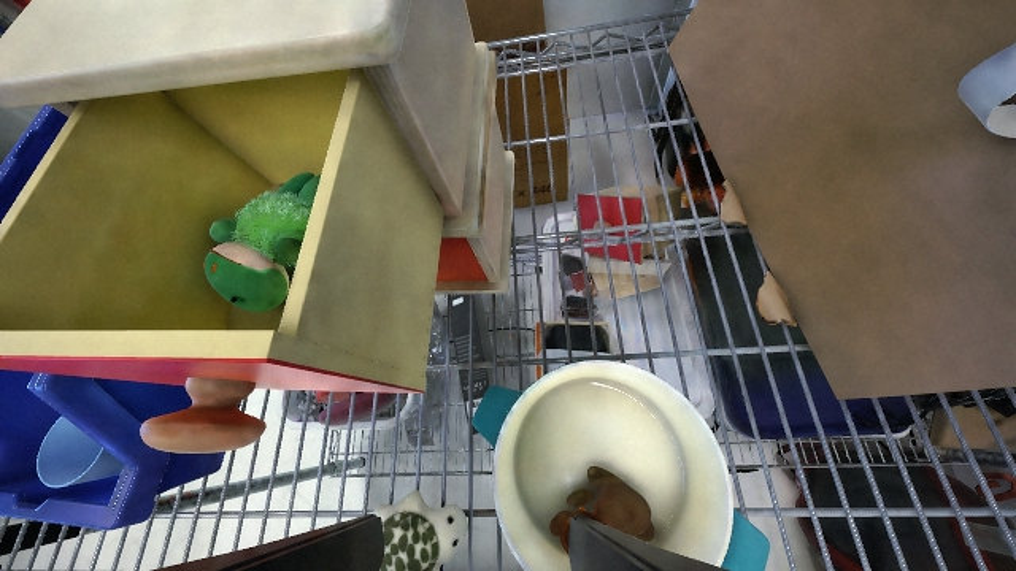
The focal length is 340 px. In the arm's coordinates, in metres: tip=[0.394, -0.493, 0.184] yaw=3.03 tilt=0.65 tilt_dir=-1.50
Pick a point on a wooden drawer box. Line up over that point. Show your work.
Wooden drawer box: at (489, 264)
Spot straight below the gripper: (532, 457)
Error right in the picture ≈ -0.024 m
Error up in the picture ≈ 0.134 m
Picture right, in the arm's axes = (cos(yaw), sin(yaw)) = (cos(3.03), sin(3.03)) = (-0.994, 0.111)
Picture up, in the arm's axes = (-sin(yaw), cos(yaw)) = (-0.111, -0.994)
Move = error right × picture right + error up × picture up = -0.024 × (-0.994, 0.111) + 0.134 × (-0.111, -0.994) = (0.009, -0.136) m
Target = tip + move = (0.394, -0.493) + (0.009, -0.136) = (0.403, -0.629) m
Length of the move = √(0.009² + (-0.136)²) = 0.136 m
Lined up already (within 0.02 m)? 0.136 ≥ 0.02, so no
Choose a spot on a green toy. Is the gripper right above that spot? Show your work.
Green toy: at (275, 235)
Spot straight below the gripper: (532, 457)
Error right in the picture ≈ -0.108 m
Error up in the picture ≈ 0.107 m
Picture right, in the arm's axes = (cos(yaw), sin(yaw)) = (cos(3.03), sin(3.03)) = (-0.994, 0.111)
Picture up, in the arm's axes = (-sin(yaw), cos(yaw)) = (-0.111, -0.994)
Move = error right × picture right + error up × picture up = -0.108 × (-0.994, 0.111) + 0.107 × (-0.111, -0.994) = (0.095, -0.118) m
Target = tip + move = (0.394, -0.493) + (0.095, -0.118) = (0.489, -0.611) m
Length of the move = √(0.095² + (-0.118)²) = 0.151 m
Lined up (within 0.02 m)? 0.151 ≥ 0.02, so no
